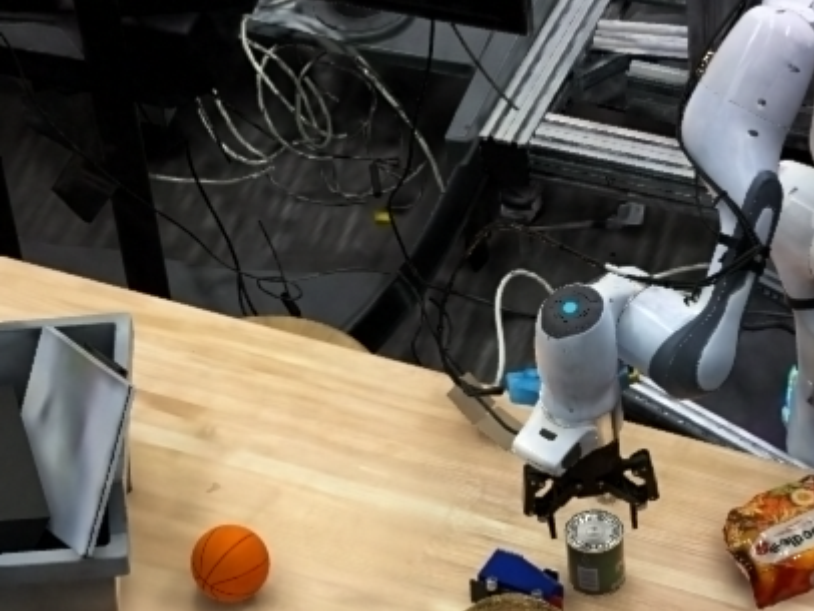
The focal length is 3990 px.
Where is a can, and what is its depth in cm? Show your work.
Position in the image: (596, 539)
Opposite edges: (592, 509), (597, 596)
Span in pixels = sqrt((597 - 592)^2 + (596 - 509)^2) = 87 px
True span ≈ 9.9 cm
Depth = focal length * true span / span in pixels = 3990 * 9.9 / 87 = 454.0 cm
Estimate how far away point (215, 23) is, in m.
5.77
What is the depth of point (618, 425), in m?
4.34
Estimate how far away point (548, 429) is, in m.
4.32
